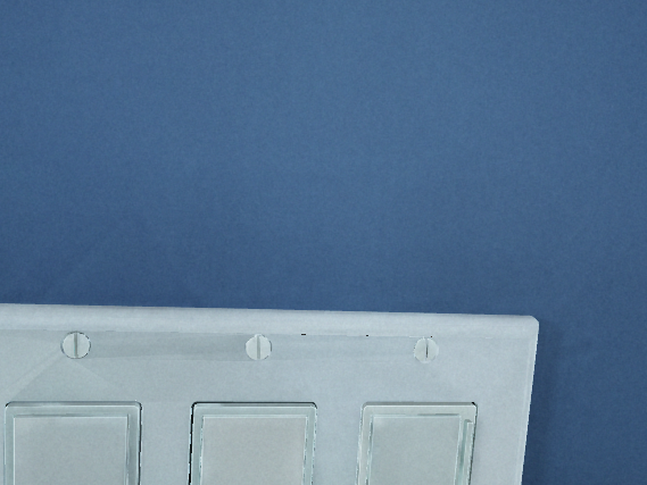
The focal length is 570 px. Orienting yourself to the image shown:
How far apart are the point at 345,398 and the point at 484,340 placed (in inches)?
1.65

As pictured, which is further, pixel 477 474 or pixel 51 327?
pixel 477 474

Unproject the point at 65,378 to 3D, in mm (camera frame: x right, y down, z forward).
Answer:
(-65, 35, 139)

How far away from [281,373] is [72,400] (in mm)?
54

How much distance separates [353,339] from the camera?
0.503 ft

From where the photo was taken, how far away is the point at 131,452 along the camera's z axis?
0.144 metres

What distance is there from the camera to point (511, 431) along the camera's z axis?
166 millimetres

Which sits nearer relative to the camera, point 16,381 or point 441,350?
point 16,381

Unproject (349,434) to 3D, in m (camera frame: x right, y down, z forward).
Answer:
(0.007, 0.053, 0.157)

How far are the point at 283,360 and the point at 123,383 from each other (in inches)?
1.64

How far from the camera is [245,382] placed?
149 millimetres

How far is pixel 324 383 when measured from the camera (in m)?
0.153

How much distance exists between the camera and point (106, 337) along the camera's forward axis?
14.0cm

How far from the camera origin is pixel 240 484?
0.493ft

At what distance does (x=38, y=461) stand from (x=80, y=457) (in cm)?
1.0

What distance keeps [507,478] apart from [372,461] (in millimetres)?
42

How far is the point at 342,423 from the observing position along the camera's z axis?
0.511ft

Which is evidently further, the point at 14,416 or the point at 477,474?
the point at 477,474

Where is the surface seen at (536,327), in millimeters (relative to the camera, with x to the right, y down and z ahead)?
(60, 24, 165)

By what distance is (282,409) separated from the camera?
151 millimetres
